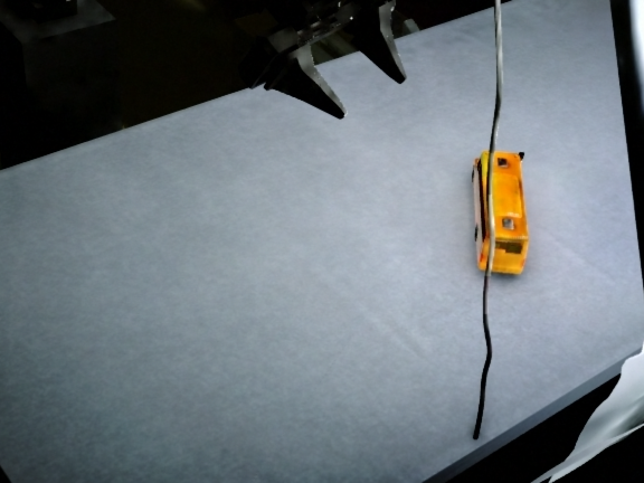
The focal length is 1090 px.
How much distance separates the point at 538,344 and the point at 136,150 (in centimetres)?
51.6

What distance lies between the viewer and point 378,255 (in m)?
1.156

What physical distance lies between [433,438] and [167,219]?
1.286 feet

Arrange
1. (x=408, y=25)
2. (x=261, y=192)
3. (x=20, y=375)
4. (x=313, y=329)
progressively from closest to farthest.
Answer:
(x=20, y=375) < (x=313, y=329) < (x=261, y=192) < (x=408, y=25)

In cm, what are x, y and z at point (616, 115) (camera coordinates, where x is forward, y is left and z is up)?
(140.7, -38.1, 16.3)

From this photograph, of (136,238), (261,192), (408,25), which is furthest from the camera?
(408,25)

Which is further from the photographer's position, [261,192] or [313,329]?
[261,192]

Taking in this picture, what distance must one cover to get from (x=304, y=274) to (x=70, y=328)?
0.242 m

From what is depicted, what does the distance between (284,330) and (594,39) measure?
759 mm

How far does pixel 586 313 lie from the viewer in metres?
1.110

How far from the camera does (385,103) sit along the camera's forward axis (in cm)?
138.8

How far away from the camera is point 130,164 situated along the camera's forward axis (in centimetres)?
124.6

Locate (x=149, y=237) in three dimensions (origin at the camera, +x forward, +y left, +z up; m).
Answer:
(1.150, 0.182, 0.004)

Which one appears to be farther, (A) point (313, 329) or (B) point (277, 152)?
(B) point (277, 152)

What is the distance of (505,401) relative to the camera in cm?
100.8

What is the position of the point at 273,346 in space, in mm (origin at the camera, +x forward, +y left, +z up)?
(1041, 46, -100)

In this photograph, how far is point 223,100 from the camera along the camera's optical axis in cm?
136.6

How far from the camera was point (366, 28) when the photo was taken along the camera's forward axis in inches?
42.46

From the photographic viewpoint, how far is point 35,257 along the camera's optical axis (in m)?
1.112

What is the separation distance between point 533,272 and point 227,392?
36.6 centimetres

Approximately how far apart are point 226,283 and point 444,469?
0.990 ft

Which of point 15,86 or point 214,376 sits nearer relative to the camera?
point 214,376

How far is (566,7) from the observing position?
1633 millimetres
